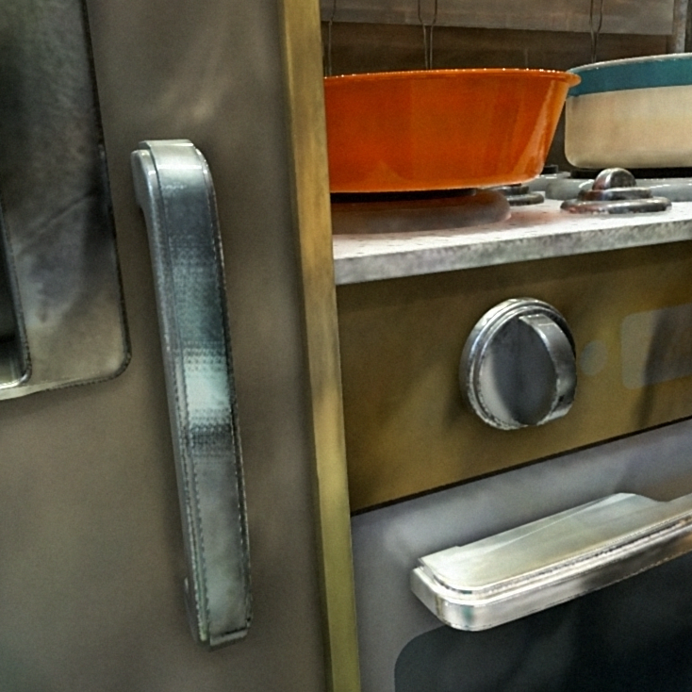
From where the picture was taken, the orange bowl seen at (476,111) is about 10.3 in away.
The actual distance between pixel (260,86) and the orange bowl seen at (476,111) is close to 3.5 in.
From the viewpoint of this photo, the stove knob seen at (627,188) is 13.0 in away.
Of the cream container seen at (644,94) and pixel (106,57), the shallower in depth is pixel (106,57).
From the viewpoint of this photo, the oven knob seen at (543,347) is 10.0 in away.
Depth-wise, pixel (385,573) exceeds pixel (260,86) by 2.7 in.
